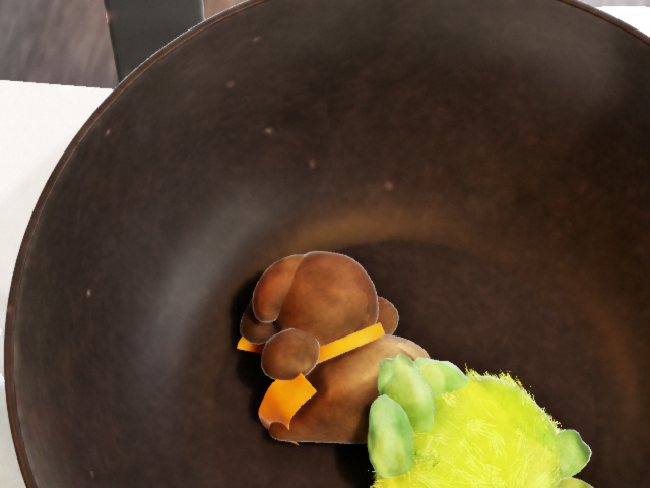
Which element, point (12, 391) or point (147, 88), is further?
point (147, 88)

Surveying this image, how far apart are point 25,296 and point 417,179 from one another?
0.369 ft

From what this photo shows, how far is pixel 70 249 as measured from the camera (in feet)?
1.21

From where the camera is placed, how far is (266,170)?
409 millimetres

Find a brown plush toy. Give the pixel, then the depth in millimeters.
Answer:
(289, 316), 386 millimeters

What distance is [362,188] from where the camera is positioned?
0.42 metres

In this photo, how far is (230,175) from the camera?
1.327 feet

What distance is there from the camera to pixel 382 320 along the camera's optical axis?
398 millimetres

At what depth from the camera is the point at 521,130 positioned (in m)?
0.41

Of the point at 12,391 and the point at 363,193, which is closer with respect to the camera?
the point at 12,391

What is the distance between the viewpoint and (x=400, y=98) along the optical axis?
407 millimetres

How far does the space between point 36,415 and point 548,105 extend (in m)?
0.14

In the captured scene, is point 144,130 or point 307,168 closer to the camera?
point 144,130

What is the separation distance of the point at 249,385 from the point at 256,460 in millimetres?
18

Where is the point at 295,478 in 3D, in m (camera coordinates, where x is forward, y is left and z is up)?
(0.395, 0.007, -0.054)

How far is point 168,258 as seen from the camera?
0.40m

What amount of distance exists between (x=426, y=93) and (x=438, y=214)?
32 millimetres

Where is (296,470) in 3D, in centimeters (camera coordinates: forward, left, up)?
(39.6, 0.7, -5.3)
